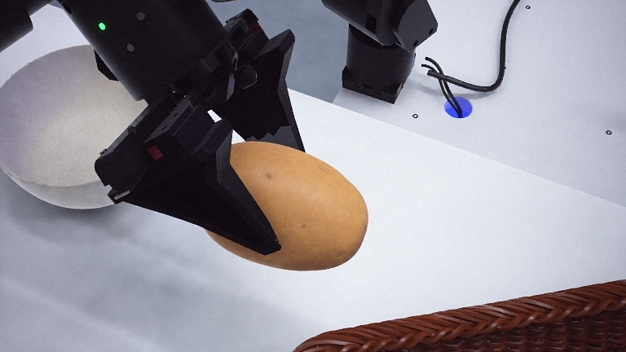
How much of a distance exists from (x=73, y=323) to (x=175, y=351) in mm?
78

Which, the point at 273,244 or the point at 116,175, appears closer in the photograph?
the point at 116,175

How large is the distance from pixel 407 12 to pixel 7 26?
0.32m

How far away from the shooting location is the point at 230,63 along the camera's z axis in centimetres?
33.3

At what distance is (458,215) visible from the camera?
548mm

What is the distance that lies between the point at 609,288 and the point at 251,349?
238mm

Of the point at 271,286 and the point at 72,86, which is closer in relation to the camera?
the point at 271,286

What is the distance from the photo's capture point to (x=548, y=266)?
52.2cm

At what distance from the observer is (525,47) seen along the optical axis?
679mm

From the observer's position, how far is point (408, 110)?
0.63m

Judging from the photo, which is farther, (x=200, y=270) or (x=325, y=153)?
(x=325, y=153)

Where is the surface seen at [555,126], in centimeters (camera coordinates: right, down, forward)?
(21.5, -4.4, 62.2)

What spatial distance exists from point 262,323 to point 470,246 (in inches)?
6.60

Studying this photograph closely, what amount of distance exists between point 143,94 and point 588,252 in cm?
36.4

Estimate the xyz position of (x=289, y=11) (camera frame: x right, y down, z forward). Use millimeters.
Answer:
(-59, -422, 1790)

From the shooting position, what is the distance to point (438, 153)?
0.58m

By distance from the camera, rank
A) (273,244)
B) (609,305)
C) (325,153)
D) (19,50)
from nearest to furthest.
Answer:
1. (273,244)
2. (609,305)
3. (325,153)
4. (19,50)

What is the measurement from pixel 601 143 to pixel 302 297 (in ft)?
0.99

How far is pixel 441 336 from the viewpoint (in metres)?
0.42

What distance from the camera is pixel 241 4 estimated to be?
180.4 centimetres

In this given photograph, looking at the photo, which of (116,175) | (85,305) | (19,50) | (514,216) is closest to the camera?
(116,175)

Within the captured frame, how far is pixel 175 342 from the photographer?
19.27 inches

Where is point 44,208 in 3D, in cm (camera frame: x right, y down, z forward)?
(-21.2, 2.5, 55.3)
